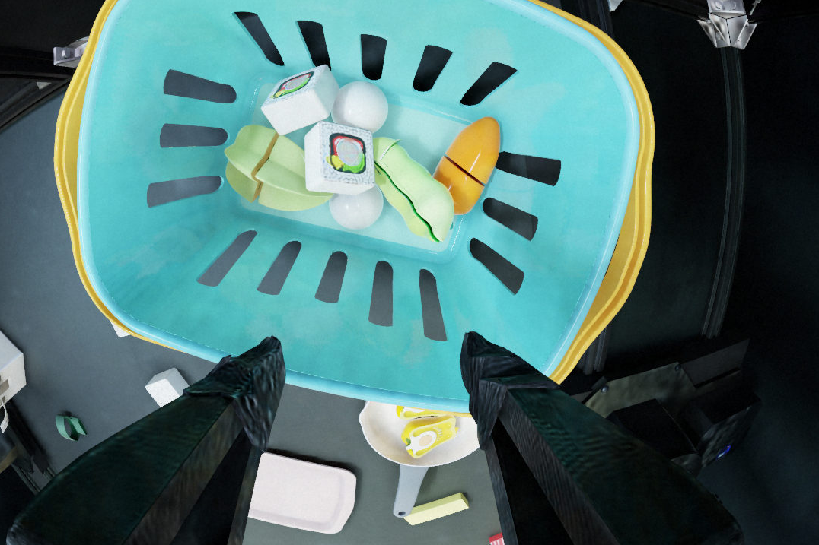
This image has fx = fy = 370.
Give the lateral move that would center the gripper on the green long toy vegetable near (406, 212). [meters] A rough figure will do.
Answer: 0.02 m right
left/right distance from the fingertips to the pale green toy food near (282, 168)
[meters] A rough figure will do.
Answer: 0.06 m left
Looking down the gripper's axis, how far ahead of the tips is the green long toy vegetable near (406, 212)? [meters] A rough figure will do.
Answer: About 0.13 m
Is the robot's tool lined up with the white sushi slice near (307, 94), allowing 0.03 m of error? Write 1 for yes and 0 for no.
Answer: 0
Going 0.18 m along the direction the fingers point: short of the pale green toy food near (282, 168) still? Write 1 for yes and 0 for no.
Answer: 0
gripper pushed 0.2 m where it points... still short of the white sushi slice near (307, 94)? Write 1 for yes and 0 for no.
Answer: 0
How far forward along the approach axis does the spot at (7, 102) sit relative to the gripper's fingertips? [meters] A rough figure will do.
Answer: About 0.20 m
